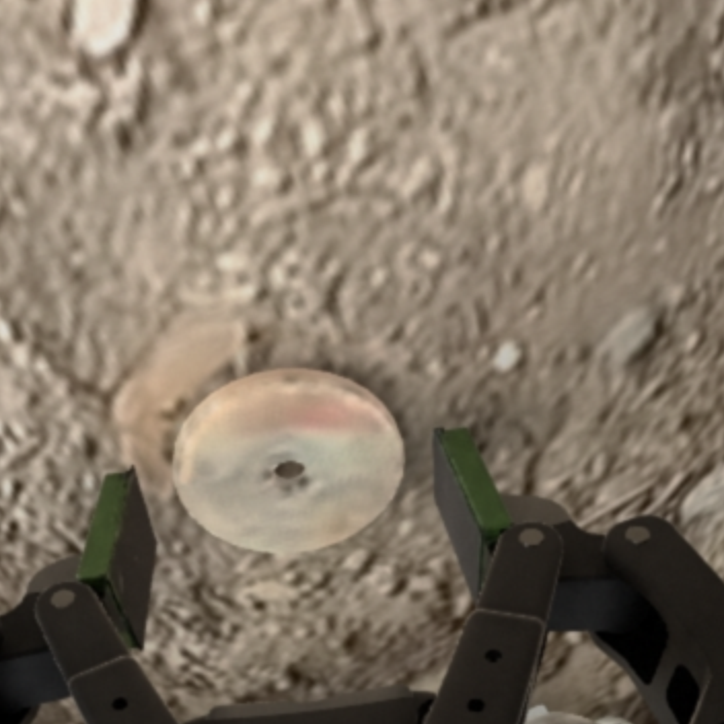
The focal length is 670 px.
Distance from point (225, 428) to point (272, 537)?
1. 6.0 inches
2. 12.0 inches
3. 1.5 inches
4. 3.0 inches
3
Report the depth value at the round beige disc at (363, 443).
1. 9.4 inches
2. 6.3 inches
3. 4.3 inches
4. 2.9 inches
2
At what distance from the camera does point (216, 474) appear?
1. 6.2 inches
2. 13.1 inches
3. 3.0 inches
1
